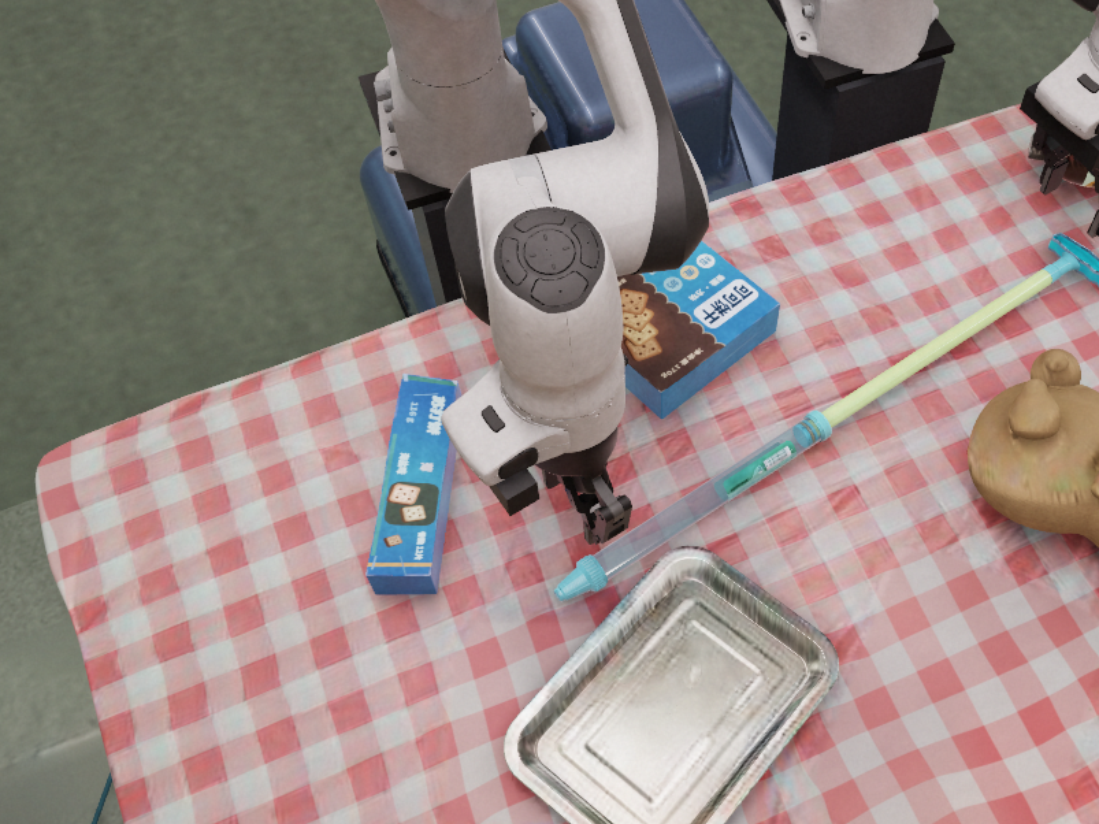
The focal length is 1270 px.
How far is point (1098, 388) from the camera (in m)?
1.271
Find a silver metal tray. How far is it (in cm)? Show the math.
Position in the image: (782, 671)
Edge pixels: (584, 641), (758, 780)
Size in the image = sqrt((758 - 584)^2 + (780 - 641)^2) = 223 px
Actual size ≈ 18.8 cm
Distance from the camera = focal length * actual size / size in the image = 1270 * 18.8 / 223 = 107.1 cm
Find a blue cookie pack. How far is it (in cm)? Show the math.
Position in the image: (397, 531)
Edge pixels: (400, 593), (430, 377)
Size in the image = sqrt((430 - 400)^2 + (593 - 377)^2) = 218 px
Actual size ≈ 21.0 cm
Distance from the camera = focal length * actual size / size in the image = 1270 * 21.0 / 218 = 122.3 cm
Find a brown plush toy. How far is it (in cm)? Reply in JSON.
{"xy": [1054, 422], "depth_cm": 108.8}
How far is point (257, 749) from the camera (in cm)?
106.9
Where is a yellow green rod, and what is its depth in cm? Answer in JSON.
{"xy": [585, 574], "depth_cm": 112.5}
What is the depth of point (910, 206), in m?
1.393
